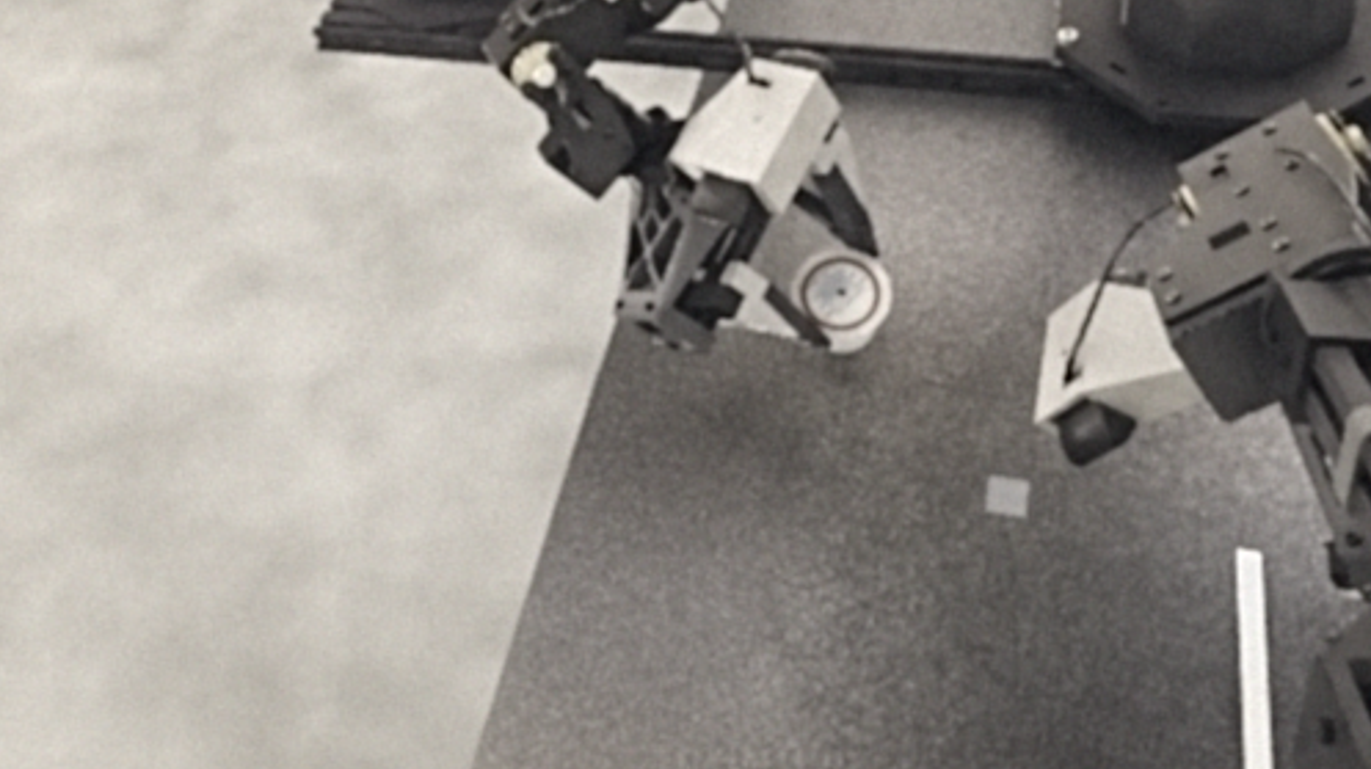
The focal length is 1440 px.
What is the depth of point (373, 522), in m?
1.681
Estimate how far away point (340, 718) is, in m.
1.509
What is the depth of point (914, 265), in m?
0.850
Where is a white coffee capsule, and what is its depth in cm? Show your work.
Location: (851, 307)
Edge pixels: (813, 256), (874, 330)
Size in pixels = √((874 − 813)² + (330 − 256)²) = 96 px
Real size ≈ 5.1 cm
Depth = focal length × real size ÷ size in pixels = 1440 × 5.1 ÷ 96 = 76.5 cm
